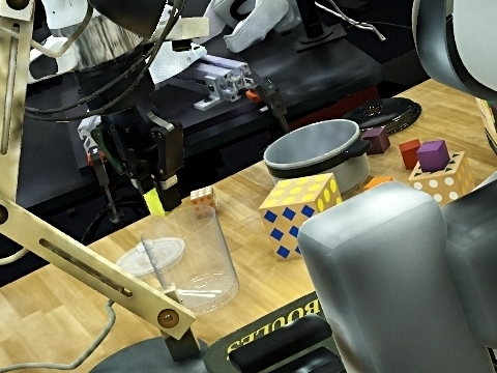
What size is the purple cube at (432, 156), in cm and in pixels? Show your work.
True size: about 3.4 cm
Opposite edges: (418, 158), (448, 154)
Apparent size = sqrt((448 - 418)^2 + (158 - 154)^2) = 30 px
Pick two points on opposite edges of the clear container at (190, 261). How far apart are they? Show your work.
True size: about 8.4 cm
Opposite edges: (156, 275), (227, 247)
Apparent size = sqrt((227 - 156)^2 + (275 - 247)^2) = 76 px
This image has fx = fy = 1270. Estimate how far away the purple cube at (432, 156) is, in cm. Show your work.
Distance = focal length * true size / apparent size = 1270 * 3.4 / 30 = 143.9 cm
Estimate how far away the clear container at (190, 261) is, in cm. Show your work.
Distance = focal length * true size / apparent size = 1270 * 8.4 / 76 = 140.4 cm
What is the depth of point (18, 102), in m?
1.182
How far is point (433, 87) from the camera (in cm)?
178.3
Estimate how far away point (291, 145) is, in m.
1.636
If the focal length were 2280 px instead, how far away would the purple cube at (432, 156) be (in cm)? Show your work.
Distance = focal length * true size / apparent size = 2280 * 3.4 / 30 = 258.4 cm
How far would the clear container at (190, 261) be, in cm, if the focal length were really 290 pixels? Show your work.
Distance = focal length * true size / apparent size = 290 * 8.4 / 76 = 32.1 cm
